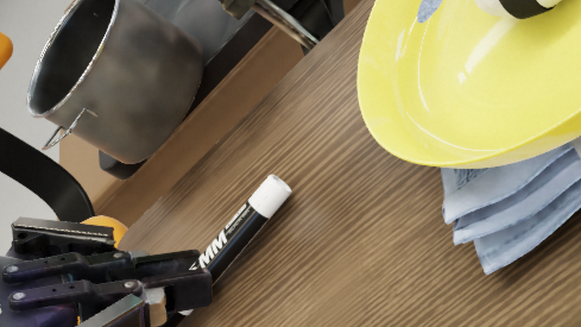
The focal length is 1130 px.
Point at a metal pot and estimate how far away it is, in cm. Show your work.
Position in the image: (98, 58)
Edge pixels: (45, 143), (171, 22)
Apparent size = √((171 - 45)² + (143 - 22)²) = 175 px
True size ≈ 10.3 cm
Distance from the camera = focal length · true size / apparent size = 1130 · 10.3 / 175 = 66.5 cm
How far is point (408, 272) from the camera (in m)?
0.493
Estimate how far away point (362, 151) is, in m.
0.563
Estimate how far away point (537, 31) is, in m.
0.443
